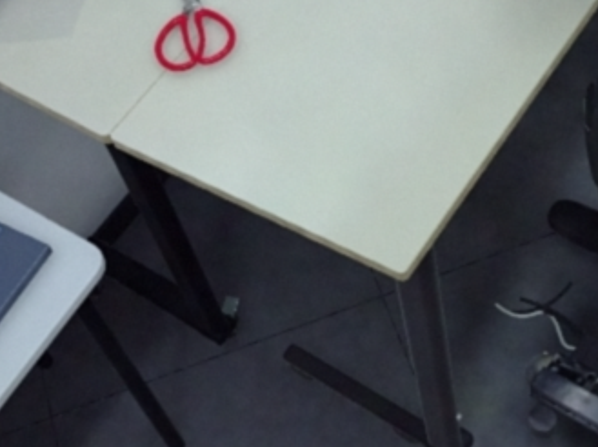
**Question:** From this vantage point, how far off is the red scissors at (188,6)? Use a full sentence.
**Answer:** The red scissors at (188,6) sit 1.52 m from the camera.

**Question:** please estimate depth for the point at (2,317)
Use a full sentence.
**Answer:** Judging by eye, the point at (2,317) is 1.52 m from the camera.

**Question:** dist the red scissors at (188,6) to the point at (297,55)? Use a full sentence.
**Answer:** Measured point to point, the red scissors at (188,6) and the point at (297,55) are 0.16 m apart.

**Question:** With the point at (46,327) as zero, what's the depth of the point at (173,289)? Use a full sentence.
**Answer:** Along the optical axis, the point at (173,289) is offset behind the point at (46,327) by 0.58 m.

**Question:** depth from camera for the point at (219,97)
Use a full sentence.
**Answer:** In camera coordinates, the point at (219,97) has a depth of 1.44 m.

